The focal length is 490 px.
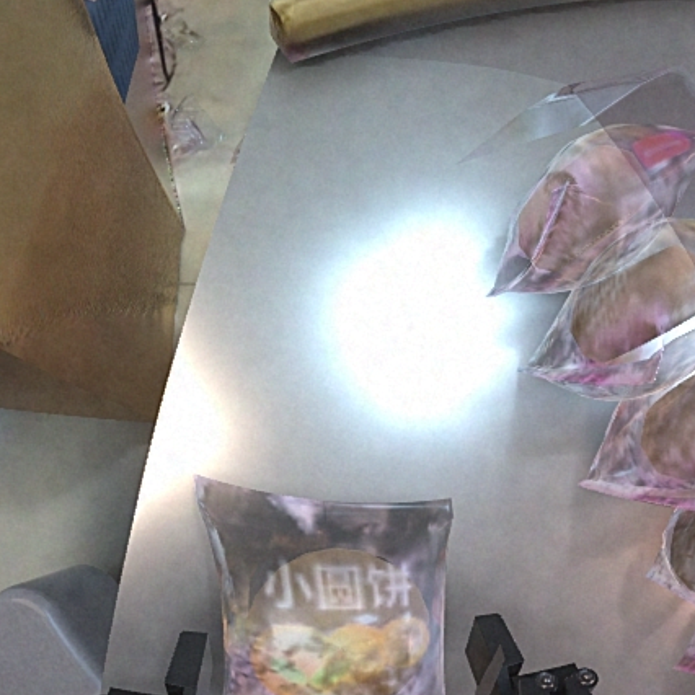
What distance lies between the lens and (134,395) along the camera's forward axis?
1.894 ft

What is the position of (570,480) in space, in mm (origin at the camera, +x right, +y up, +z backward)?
(79, -48, -160)

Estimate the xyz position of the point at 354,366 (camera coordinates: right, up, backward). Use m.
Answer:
(0.002, -0.006, -0.164)

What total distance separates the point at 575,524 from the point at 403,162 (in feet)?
0.496

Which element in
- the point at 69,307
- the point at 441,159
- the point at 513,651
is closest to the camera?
the point at 513,651

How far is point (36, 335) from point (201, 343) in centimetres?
26.1

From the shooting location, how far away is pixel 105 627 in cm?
49.4

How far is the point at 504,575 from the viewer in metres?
0.151

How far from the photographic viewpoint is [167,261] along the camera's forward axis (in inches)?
28.53

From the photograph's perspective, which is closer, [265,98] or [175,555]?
[175,555]

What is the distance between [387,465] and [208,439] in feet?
0.191

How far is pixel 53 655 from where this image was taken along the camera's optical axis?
1.333 ft

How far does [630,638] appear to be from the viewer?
14.7 centimetres

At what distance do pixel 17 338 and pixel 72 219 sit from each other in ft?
0.464

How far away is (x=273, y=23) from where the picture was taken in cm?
18.5

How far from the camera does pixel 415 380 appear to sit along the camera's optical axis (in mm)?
164

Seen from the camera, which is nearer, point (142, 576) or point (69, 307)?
point (142, 576)

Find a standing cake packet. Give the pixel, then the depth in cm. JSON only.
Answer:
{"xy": [570, 229], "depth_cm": 12.4}
